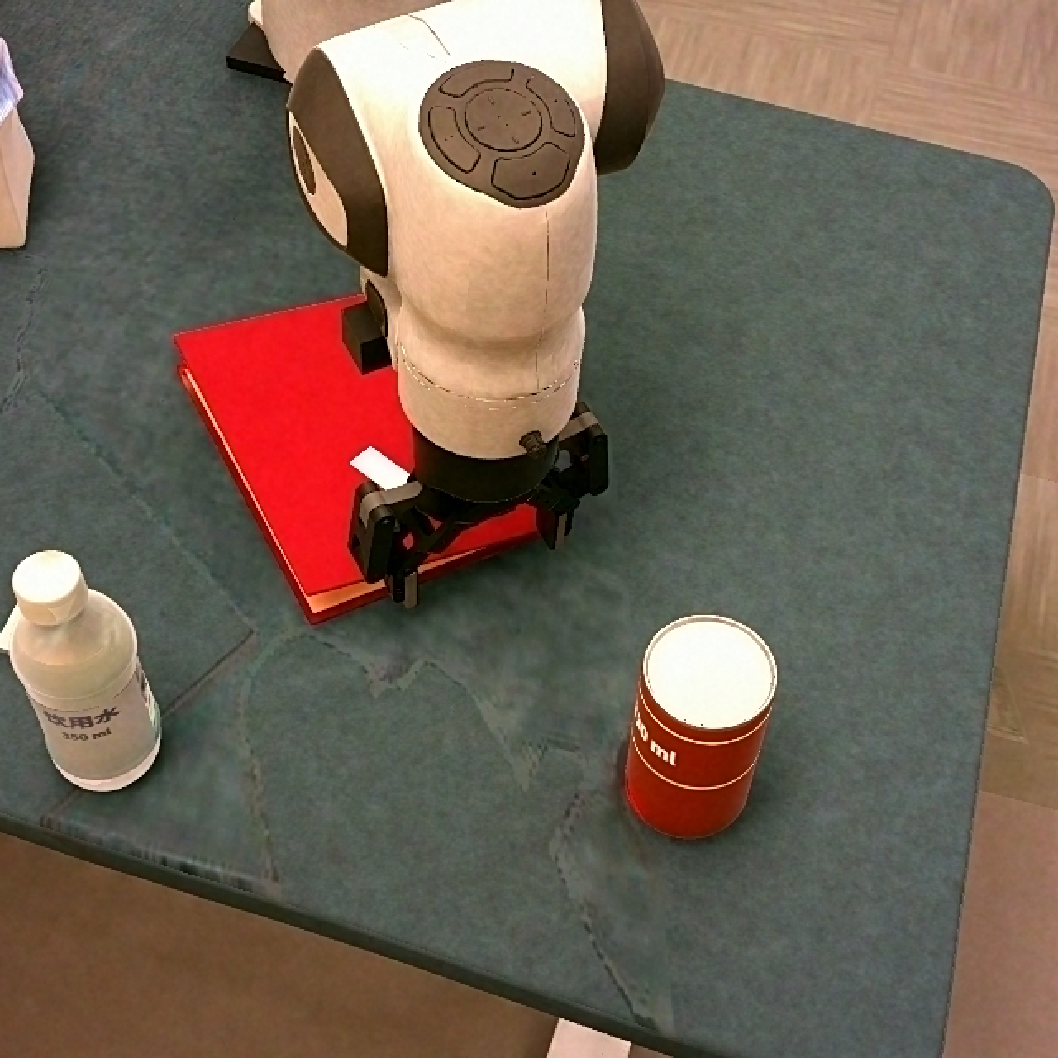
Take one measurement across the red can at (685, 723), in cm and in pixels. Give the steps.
Actual span: about 6.4 cm
Endpoints: (635, 711), (761, 742)
Span in pixels = sqrt((761 - 635)^2 + (742 - 711)^2) = 130 px
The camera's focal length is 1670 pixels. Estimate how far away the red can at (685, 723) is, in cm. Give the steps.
Depth = focal length * actual span / span in pixels = 1670 * 6.4 / 130 = 82.2 cm
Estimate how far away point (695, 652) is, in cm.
81.1
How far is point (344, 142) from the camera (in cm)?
72.9
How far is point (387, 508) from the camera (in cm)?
85.2
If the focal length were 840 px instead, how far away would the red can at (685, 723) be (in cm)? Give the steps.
Depth = focal length * actual span / span in pixels = 840 * 6.4 / 130 = 41.4 cm
